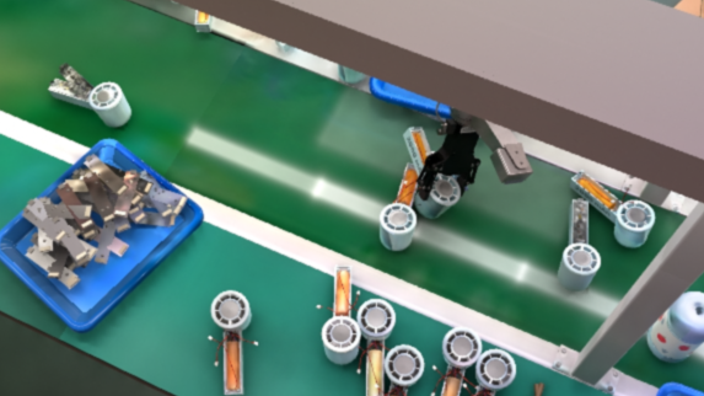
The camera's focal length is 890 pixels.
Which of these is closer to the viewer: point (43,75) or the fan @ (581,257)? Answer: the fan @ (581,257)
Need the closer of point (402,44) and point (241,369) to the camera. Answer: point (402,44)
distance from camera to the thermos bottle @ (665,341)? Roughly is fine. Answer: 1.3 meters
